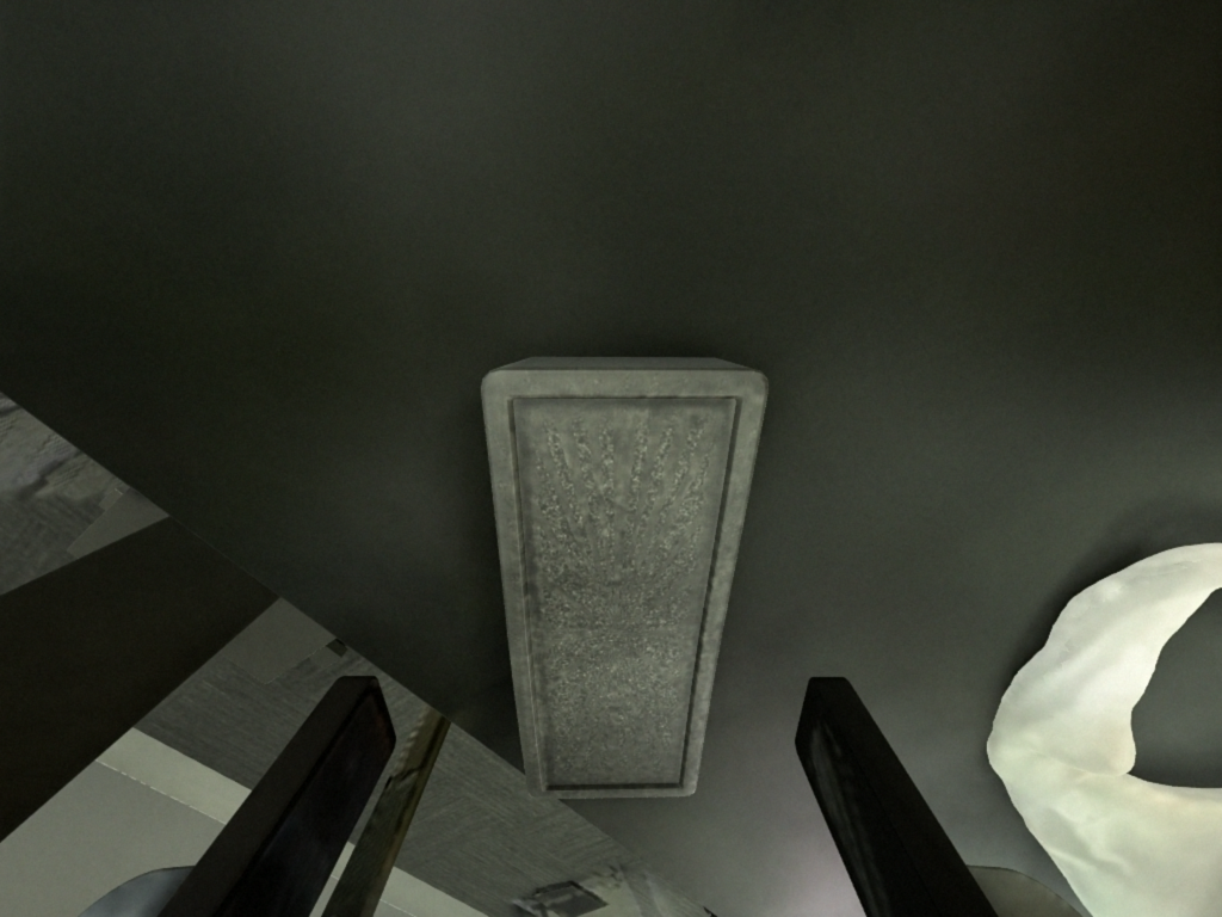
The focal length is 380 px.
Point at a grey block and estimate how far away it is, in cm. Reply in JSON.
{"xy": [611, 671], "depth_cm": 9.2}
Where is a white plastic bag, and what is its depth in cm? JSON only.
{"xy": [1071, 800], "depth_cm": 14.0}
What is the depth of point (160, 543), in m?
0.22
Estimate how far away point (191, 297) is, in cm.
8.7
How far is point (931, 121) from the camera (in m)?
0.07
